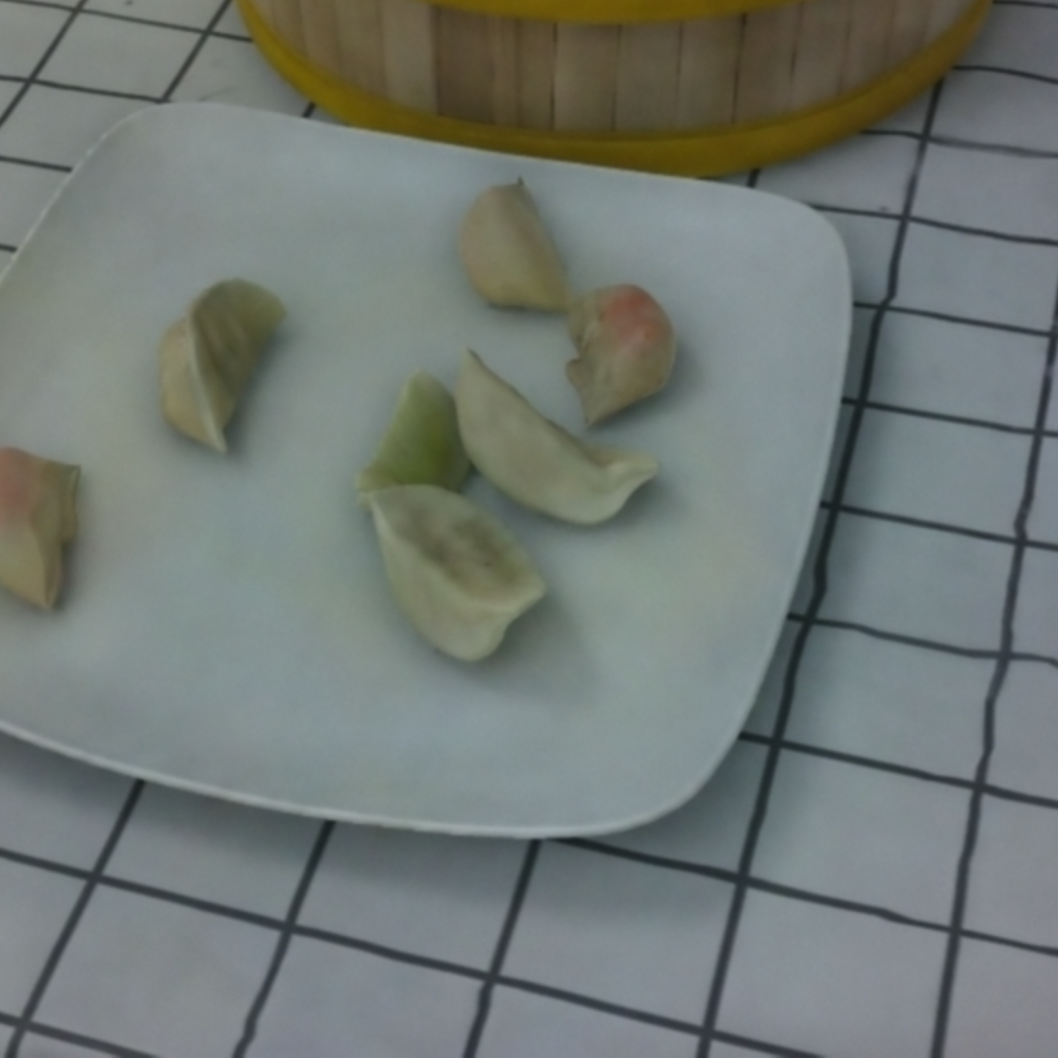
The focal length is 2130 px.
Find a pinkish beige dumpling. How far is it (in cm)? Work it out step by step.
Location: (23, 529)
Edge pixels: (2, 585), (37, 456)
Size in pixels = sqrt((37 - 2)^2 + (585 - 456)^2) = 134 px
True size: about 3.5 cm
Depth = focal length * true size / size in pixels = 2130 * 3.5 / 134 = 55.6 cm
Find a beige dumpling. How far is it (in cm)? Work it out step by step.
Location: (463, 583)
Edge pixels: (397, 604), (491, 511)
Size in pixels = sqrt((491 - 397)^2 + (604 - 511)^2) = 132 px
True size: about 3.4 cm
Depth = focal length * true size / size in pixels = 2130 * 3.4 / 132 = 54.9 cm
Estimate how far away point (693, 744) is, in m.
0.479
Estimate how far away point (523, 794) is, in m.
0.480
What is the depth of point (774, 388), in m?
0.567
